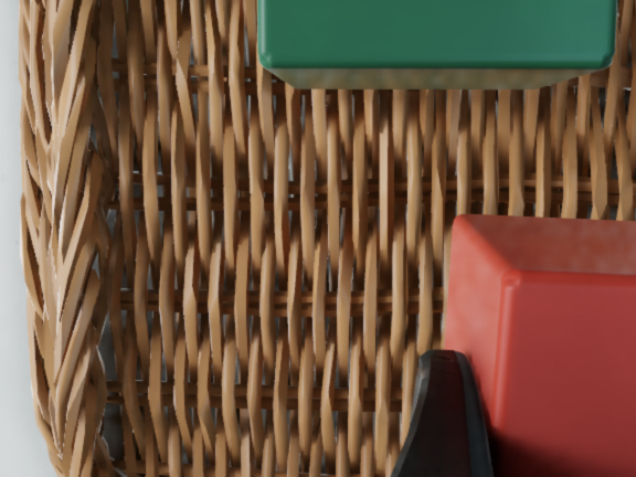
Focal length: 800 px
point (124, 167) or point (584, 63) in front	point (584, 63)
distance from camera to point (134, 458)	0.18 metres
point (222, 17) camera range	0.17 metres
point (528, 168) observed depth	0.17 metres
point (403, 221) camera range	0.17 metres
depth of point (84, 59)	0.16 metres
